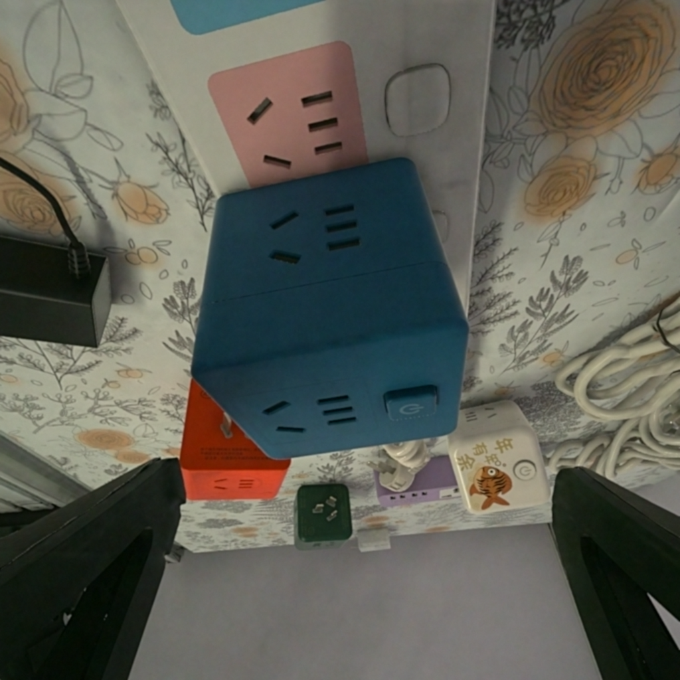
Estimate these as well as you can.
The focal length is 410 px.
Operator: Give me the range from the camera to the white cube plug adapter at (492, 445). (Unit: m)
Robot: Depth: 0.269 m.
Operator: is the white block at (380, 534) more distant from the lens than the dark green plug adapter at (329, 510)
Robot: Yep.
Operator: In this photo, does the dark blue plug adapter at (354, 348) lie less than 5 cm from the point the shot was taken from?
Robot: Nope.
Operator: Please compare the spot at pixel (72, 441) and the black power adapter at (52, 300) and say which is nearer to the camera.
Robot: Looks like the black power adapter at (52, 300).
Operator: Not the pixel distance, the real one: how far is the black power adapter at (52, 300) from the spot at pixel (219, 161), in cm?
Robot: Roughly 9.2 cm in a straight line.
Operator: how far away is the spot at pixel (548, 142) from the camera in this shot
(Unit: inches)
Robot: Looks like 5.8 in.
